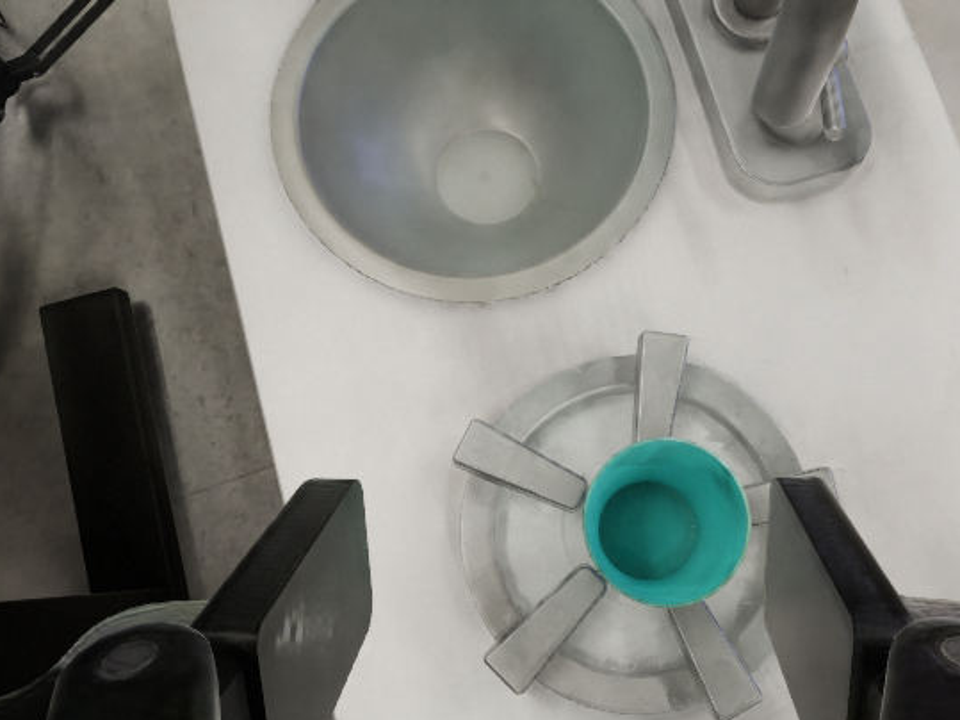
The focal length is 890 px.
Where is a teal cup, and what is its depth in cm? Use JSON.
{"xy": [681, 496], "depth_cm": 32.6}
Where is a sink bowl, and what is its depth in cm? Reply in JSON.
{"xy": [421, 195], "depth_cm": 42.4}
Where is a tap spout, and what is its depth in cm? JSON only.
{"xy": [795, 63], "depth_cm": 24.6}
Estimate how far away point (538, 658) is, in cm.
30.3
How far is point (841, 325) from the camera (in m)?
0.357
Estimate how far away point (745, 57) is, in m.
0.362
